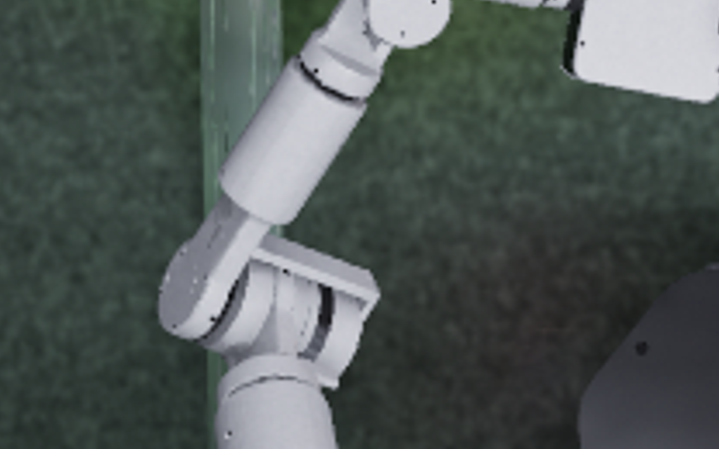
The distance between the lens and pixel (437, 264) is 3.61 m.
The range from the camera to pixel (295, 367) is 2.70 m.
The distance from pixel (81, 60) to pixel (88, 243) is 0.20 m.
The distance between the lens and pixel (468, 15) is 3.60 m.
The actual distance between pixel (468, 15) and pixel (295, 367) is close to 0.98 m.
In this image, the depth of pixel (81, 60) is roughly 3.66 m.
